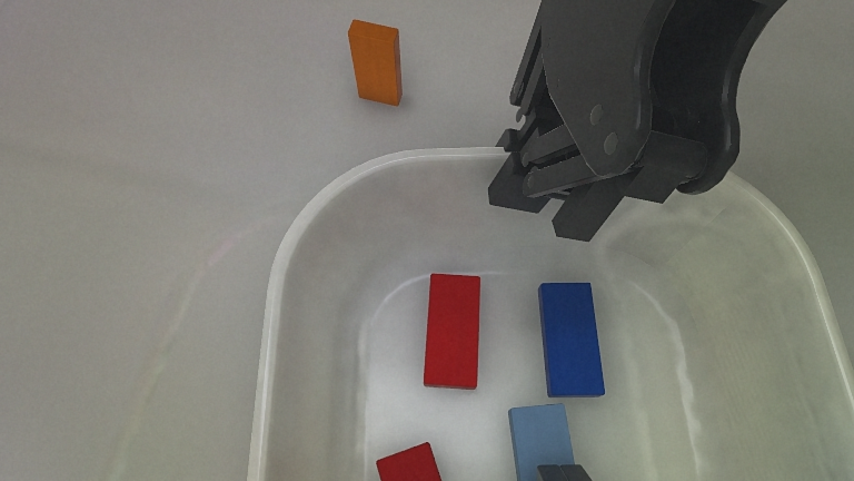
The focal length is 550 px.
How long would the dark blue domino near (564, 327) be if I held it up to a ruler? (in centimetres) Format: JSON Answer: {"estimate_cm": 4.3}
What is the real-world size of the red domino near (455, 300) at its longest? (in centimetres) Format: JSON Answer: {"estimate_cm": 4.3}
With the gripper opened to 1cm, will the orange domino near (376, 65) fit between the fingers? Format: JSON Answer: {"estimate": false}
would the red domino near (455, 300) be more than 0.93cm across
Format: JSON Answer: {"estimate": true}
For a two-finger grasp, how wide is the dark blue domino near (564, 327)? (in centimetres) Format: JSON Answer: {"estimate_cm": 2.1}
